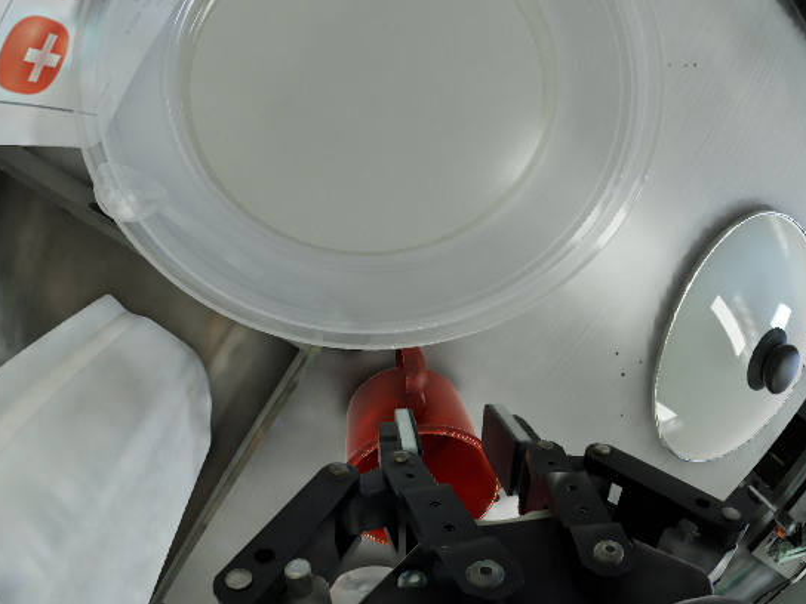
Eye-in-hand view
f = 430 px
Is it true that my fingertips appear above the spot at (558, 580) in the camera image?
yes

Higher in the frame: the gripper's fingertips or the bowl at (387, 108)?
the bowl at (387, 108)

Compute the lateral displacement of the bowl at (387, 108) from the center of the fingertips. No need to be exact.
2 cm to the left

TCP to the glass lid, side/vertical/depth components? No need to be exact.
25 cm to the right / 2 cm up / 8 cm forward

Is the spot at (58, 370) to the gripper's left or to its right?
left

